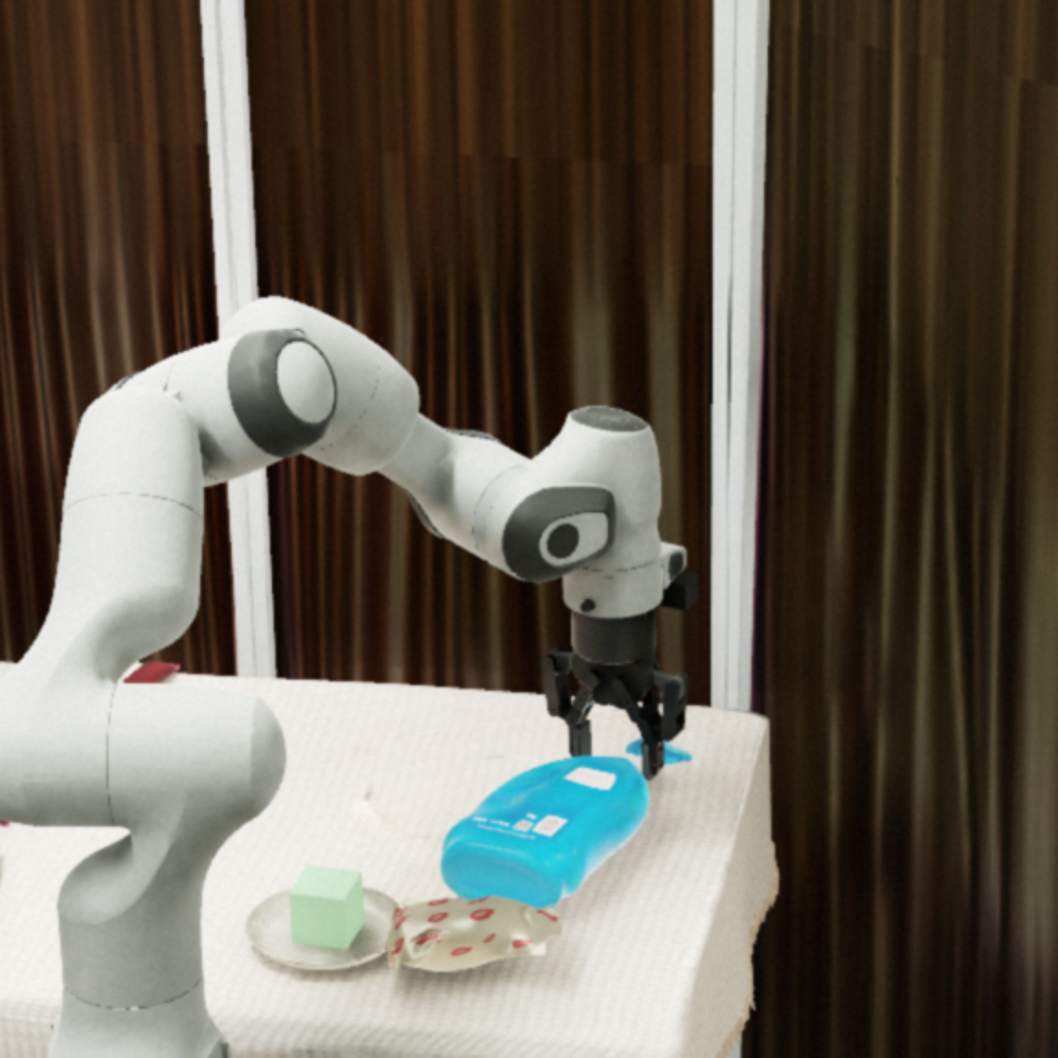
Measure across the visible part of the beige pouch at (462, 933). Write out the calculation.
Actual size ≈ 14.7 cm
Endpoints: (388, 937), (561, 930)
Apparent size = √((561 - 388)² + (937 - 930)²) = 173 px
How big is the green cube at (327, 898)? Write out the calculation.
Actual size ≈ 6.7 cm
Endpoints: (322, 945), (331, 868)
Apparent size = √((331 - 322)² + (945 - 868)²) = 78 px
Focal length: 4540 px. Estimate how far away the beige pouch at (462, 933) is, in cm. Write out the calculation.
Distance from the camera = focal length × actual size / apparent size = 4540 × 14.7 / 173 = 385.8 cm
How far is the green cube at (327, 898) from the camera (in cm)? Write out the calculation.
Distance from the camera = focal length × actual size / apparent size = 4540 × 6.7 / 78 = 390.0 cm
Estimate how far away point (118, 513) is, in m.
3.495
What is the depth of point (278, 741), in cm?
345.2
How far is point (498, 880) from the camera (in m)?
3.912
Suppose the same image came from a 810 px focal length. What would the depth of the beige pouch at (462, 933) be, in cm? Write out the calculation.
Distance from the camera = focal length × actual size / apparent size = 810 × 14.7 / 173 = 68.8 cm
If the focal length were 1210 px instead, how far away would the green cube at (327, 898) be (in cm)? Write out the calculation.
Distance from the camera = focal length × actual size / apparent size = 1210 × 6.7 / 78 = 103.9 cm
